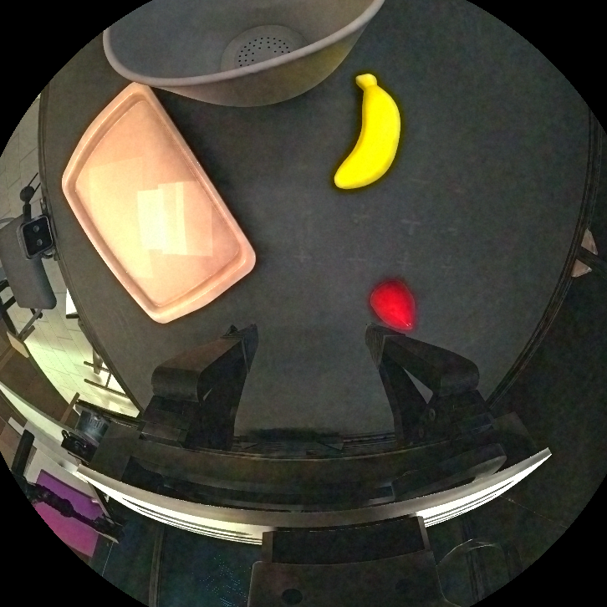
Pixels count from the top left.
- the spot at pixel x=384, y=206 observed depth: 181 mm
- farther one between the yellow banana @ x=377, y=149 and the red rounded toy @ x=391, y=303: the red rounded toy
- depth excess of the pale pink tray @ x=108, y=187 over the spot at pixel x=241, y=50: 55 mm
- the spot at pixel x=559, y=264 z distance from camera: 200 mm
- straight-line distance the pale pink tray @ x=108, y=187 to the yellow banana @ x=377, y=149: 242 mm
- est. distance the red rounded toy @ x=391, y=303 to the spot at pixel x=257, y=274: 125 mm
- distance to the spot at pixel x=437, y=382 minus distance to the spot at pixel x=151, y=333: -185 mm
